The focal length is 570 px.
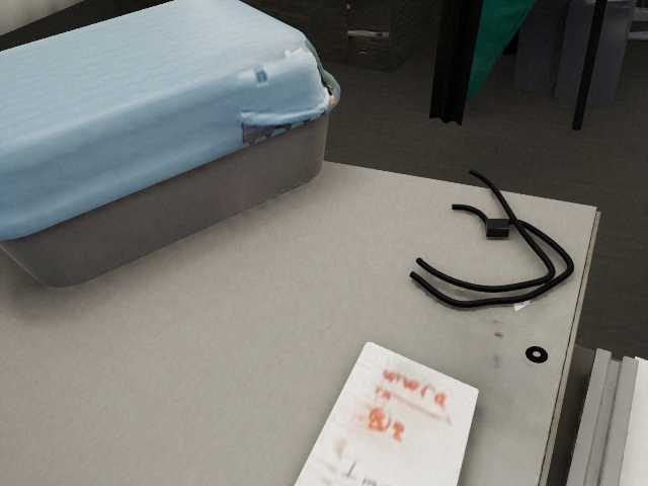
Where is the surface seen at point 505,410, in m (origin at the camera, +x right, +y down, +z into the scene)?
(0.123, 0.113, 0.385)

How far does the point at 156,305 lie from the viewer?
1.642ft

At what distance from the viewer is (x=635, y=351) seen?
1.599 m

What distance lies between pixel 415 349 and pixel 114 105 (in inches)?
12.39

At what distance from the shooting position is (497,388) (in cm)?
39.9

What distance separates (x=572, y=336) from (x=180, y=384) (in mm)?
299

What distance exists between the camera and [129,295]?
1.688 ft

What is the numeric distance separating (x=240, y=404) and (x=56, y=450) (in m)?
0.132

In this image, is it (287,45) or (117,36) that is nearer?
(287,45)

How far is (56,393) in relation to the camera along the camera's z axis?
439mm

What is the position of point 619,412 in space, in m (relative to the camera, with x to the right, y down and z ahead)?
(0.276, 0.159, 0.531)

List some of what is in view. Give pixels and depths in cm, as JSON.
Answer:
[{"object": "black cable", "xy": [497, 224], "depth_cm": 51.2}, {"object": "blue container", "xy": [68, 124], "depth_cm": 45.9}]

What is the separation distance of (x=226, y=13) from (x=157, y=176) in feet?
0.731

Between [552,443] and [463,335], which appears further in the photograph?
[463,335]

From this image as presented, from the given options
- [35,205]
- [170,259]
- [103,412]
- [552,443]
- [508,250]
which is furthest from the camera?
[170,259]

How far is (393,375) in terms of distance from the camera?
1.304ft

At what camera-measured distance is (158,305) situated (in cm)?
50.0

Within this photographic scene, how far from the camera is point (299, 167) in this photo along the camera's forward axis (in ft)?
1.952
